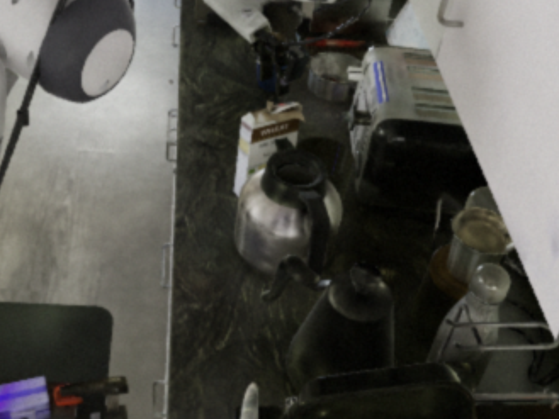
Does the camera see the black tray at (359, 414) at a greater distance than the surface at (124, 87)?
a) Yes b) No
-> b
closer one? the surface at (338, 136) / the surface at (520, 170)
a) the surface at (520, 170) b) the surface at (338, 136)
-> a
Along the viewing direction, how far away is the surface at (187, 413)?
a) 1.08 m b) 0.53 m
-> a
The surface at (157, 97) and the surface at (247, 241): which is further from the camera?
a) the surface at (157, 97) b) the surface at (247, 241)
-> a
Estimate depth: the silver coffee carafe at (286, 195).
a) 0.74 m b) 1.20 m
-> b
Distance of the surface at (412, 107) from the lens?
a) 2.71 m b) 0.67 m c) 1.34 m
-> c
